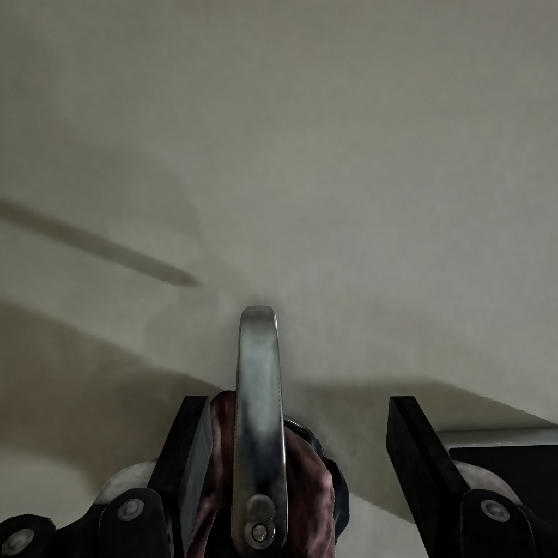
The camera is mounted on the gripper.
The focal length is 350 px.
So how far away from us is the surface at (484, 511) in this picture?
2.7 inches
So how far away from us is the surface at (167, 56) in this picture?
11.8 inches
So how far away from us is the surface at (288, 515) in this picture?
6.4 inches
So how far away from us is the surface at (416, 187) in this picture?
11.0 inches
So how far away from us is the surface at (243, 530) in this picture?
6.3 inches
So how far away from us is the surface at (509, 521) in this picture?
2.6 inches
